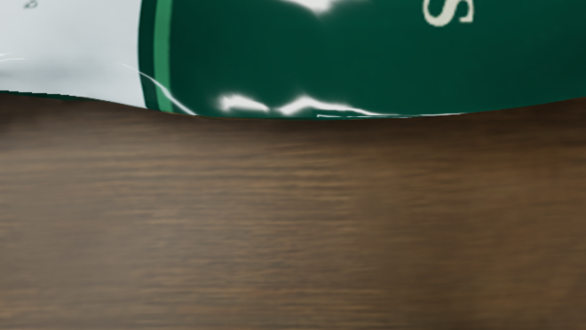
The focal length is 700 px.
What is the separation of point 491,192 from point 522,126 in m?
0.016

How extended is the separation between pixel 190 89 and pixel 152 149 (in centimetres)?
3.3

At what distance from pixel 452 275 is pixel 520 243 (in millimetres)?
16

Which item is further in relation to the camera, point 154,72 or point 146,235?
point 146,235

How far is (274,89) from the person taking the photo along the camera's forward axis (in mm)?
128

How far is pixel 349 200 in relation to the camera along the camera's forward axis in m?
0.150

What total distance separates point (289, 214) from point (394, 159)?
0.026 metres

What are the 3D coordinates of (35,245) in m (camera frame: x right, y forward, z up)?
(-0.057, 0.166, -0.018)

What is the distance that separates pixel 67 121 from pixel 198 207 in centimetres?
3.6

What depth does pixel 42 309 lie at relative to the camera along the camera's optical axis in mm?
165

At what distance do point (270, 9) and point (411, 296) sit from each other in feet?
0.215

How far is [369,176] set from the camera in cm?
14.9

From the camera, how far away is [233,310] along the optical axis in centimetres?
15.5

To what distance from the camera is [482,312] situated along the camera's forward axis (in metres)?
0.142

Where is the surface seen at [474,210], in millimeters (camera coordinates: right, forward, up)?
(38, 144, -10)

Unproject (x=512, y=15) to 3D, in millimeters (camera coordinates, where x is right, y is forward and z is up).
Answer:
(38, 116, 26)

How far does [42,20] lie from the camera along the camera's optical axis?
13.1 centimetres

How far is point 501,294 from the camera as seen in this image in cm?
14.2

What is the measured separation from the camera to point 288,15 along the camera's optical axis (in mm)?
129
